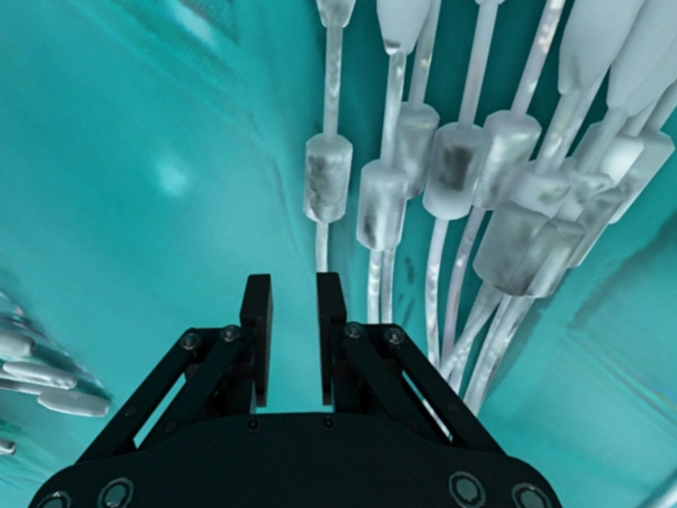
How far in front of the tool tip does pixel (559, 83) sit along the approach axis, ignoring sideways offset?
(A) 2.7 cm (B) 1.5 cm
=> (B)
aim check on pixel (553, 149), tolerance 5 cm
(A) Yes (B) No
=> (B)
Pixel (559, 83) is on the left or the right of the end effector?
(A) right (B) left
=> (A)
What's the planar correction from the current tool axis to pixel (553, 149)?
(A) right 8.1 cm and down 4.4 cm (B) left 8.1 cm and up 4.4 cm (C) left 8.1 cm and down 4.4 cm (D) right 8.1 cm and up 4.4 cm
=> (D)
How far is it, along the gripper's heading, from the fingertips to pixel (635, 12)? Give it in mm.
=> 11 mm
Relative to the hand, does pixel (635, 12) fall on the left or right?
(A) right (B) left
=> (A)
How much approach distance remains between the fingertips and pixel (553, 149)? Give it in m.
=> 0.013 m
